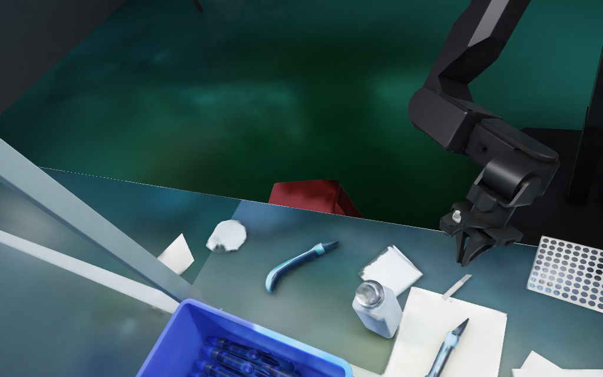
1. Between the bottle at [376, 320] and the white crumpled rag at [221, 244], which is further from where the shot was taken?
The white crumpled rag.
2. Estimate the camera's range to pixel [531, 373]. Use inches. Round it.
24 in.
3. How far into the scene is the folded white cloth at [396, 276], counting from the camera? Use inches. Round it.
31 in.
